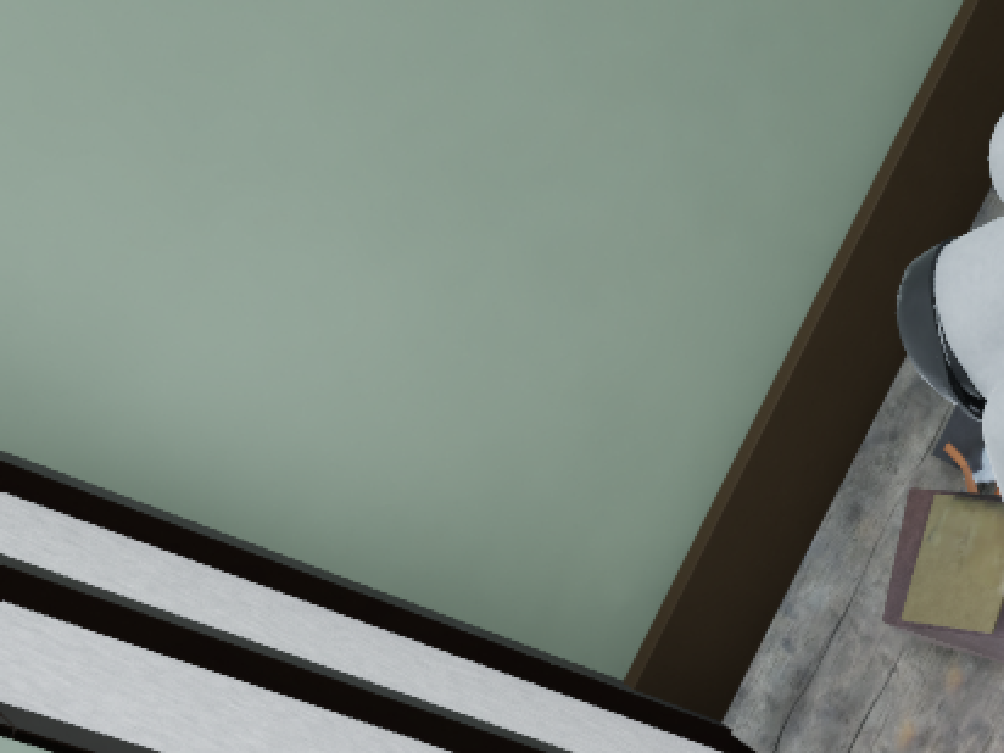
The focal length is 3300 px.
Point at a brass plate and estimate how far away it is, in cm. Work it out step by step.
Pixel: (966, 556)
Endpoints: (948, 626), (980, 499)
Span in the image = sqrt((980 - 948)^2 + (626 - 499)^2) = 131 px
Real span: about 10.8 cm
Distance = focal length * real span / span in the image = 3300 * 10.8 / 131 = 272.1 cm
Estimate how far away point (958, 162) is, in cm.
291.3
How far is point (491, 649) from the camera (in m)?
2.79
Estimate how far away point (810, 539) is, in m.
2.97
